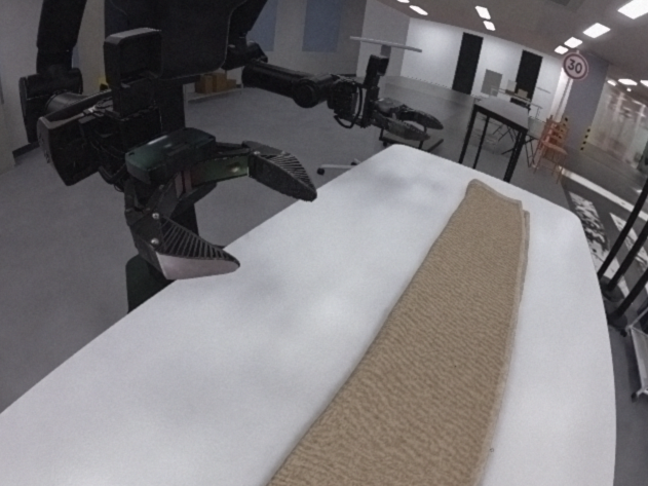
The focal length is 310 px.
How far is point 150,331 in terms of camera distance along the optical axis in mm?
307

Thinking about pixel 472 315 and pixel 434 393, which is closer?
pixel 434 393

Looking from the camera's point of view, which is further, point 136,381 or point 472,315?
point 472,315

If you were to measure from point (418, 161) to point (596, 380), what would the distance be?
667 mm

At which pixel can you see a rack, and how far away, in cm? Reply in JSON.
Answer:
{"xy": [636, 397], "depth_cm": 92.1}

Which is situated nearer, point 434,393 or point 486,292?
point 434,393

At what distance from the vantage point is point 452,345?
319mm

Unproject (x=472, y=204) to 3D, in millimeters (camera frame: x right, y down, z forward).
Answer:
(314, -80, 607)

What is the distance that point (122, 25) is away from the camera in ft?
1.447

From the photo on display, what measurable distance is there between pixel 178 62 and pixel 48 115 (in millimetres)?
288

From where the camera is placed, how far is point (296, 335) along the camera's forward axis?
0.331 metres

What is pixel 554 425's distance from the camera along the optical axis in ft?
0.781

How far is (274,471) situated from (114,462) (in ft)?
0.480

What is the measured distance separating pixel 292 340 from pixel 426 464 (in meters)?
0.187

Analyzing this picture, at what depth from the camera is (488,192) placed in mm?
654

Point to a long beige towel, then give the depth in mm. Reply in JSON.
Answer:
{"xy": [449, 316], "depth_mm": 353}

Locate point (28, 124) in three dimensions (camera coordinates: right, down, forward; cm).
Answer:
(-50.0, -19.9, 33.3)

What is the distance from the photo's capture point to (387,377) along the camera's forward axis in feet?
0.930

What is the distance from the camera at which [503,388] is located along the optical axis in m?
0.271
